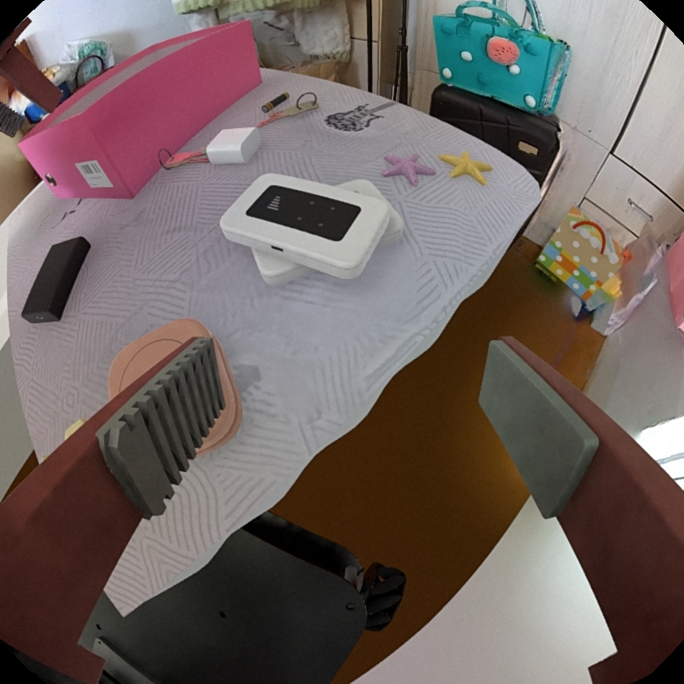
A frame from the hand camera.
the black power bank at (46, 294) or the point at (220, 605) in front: the black power bank at (46, 294)
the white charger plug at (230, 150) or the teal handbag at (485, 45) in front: the white charger plug
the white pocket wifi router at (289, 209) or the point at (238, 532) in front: the white pocket wifi router at (289, 209)
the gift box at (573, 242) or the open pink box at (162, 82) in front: the open pink box
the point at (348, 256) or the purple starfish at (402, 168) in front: the point at (348, 256)
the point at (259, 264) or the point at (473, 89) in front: the point at (259, 264)
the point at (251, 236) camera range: 0.17 metres
